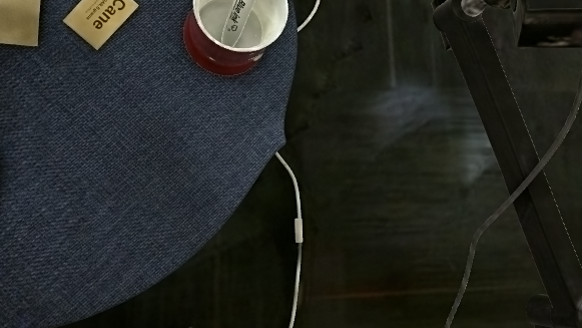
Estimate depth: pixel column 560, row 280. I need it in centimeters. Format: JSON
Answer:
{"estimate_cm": 42.6}
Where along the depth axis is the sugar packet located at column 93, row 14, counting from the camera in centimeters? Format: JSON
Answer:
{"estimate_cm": 63.9}
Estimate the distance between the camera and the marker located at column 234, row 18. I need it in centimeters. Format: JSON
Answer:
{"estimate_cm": 63.0}
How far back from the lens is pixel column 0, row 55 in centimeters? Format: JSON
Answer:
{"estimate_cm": 61.4}
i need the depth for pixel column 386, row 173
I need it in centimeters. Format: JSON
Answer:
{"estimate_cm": 148.5}
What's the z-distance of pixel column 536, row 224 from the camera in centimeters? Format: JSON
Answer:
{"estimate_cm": 42.9}
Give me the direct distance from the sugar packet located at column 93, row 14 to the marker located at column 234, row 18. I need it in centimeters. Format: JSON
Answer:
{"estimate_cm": 14.9}
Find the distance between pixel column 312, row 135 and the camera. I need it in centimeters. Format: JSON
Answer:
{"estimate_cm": 144.7}
